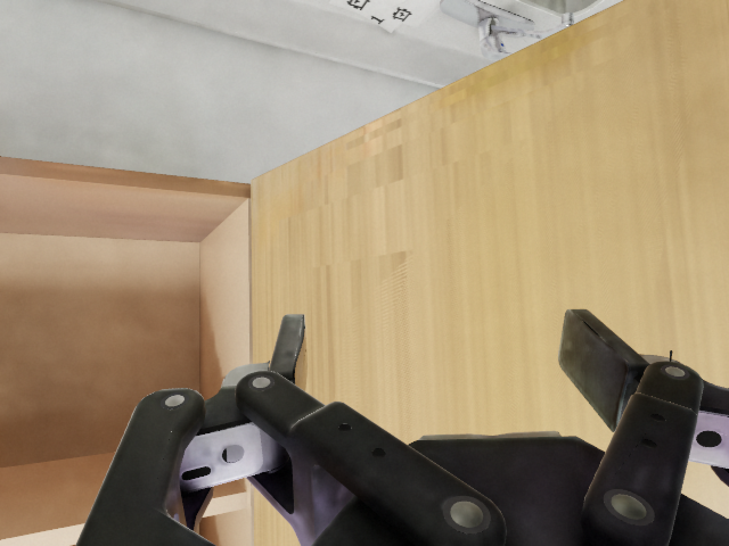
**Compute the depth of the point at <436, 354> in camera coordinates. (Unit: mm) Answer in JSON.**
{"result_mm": 350}

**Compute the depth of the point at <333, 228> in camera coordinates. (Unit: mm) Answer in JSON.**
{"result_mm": 446}

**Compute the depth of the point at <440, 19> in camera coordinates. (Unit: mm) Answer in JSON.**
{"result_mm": 1075}

